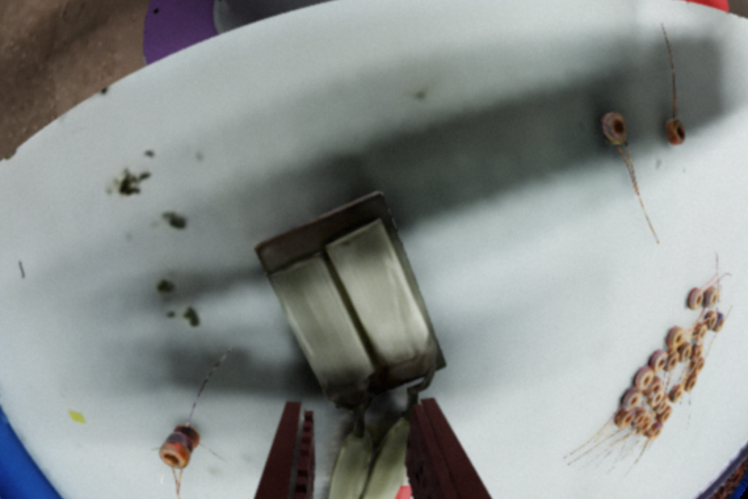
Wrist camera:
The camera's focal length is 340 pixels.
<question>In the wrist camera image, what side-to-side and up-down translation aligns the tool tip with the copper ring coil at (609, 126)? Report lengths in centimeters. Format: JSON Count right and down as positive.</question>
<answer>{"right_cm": 10, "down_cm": -9}</answer>
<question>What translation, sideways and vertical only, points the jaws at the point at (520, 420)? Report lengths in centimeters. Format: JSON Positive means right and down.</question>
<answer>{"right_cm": 8, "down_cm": 4}</answer>
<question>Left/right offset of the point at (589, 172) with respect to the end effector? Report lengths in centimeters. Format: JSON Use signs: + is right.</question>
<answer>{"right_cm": 10}</answer>
